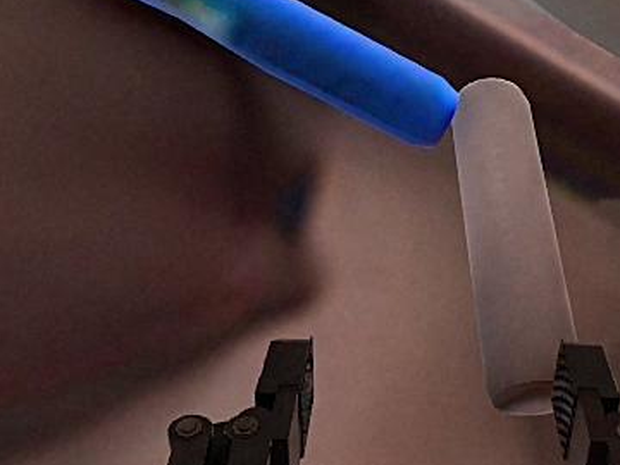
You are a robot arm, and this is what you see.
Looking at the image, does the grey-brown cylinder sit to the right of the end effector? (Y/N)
Y.
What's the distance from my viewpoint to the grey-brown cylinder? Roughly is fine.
0.29 meters.
